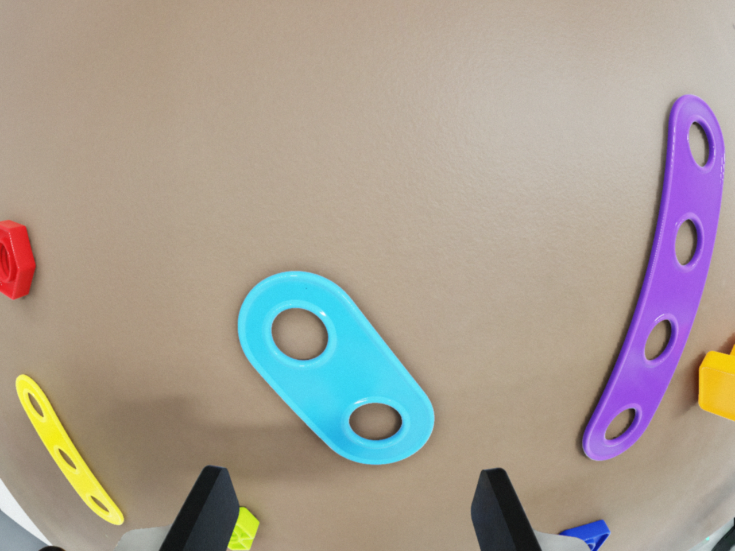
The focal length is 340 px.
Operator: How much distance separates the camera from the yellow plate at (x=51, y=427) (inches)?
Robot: approx. 6.3 in
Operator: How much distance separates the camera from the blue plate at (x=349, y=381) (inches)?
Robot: approx. 5.3 in
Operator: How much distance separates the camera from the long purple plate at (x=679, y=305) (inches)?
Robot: approx. 4.8 in
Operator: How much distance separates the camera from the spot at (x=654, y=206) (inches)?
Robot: approx. 4.6 in
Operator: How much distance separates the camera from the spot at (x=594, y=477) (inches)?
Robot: approx. 6.0 in
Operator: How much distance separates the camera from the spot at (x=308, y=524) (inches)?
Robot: approx. 6.5 in
